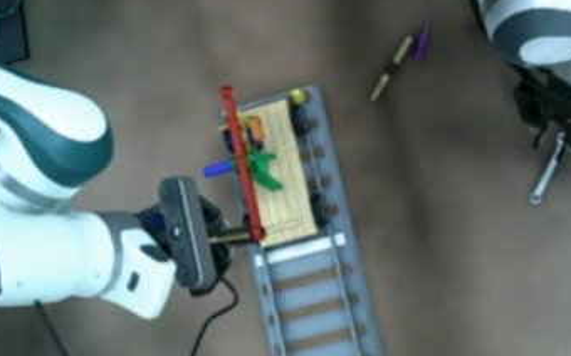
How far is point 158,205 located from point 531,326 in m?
0.561

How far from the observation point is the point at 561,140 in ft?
3.936

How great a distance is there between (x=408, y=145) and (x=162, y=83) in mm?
409

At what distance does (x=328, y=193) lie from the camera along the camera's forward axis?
4.228ft

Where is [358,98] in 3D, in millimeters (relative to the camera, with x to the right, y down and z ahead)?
(110, -120, 1301)

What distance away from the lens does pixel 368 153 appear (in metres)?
1.288

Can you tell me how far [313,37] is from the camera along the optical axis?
1.332 m

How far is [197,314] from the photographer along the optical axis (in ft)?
4.397

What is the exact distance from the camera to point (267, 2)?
1359mm

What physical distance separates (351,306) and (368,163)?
0.208 m

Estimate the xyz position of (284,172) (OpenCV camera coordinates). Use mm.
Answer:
(-1, -9, 1259)

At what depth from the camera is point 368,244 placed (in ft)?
4.181

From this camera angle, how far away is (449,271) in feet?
4.056

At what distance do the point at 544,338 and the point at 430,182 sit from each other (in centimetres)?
26.9
